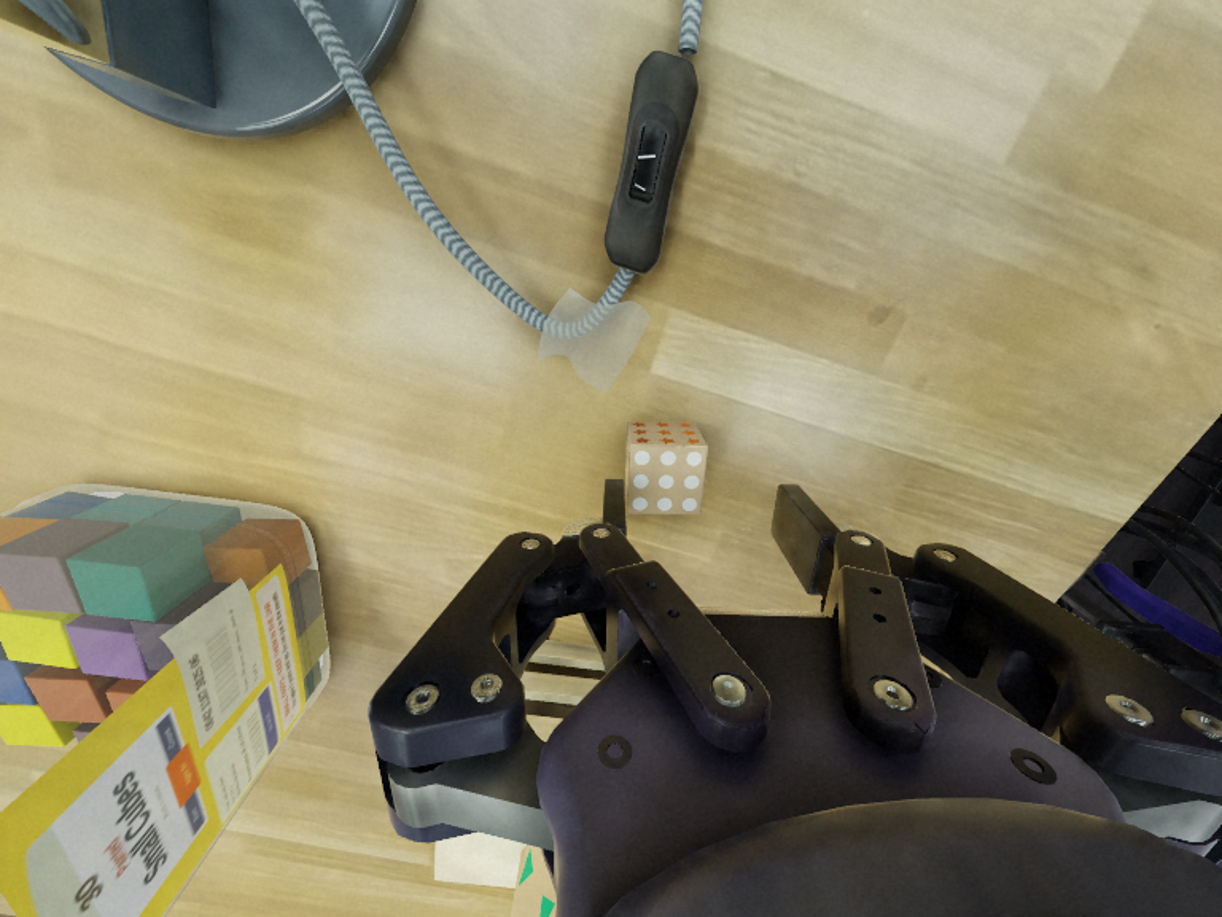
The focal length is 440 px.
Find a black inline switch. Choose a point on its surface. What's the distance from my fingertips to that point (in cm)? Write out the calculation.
Where the fingertips would meet: pixel (698, 499), depth ≈ 16.9 cm
Black inline switch: pixel (637, 183), depth ≈ 14.0 cm
Forward = object depth − fingertip depth = 14.0 − 16.9 = -2.9 cm
Right of the fingertips ≈ -2.5 cm
Down from the fingertips ≈ -10.3 cm
Total distance = √(forward² + right² + down²) = √((-2.9)² + (-2.5)² + (-10.3)²) = 11.0 cm
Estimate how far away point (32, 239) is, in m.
0.17
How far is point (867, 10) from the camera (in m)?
0.14
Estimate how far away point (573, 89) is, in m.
0.15
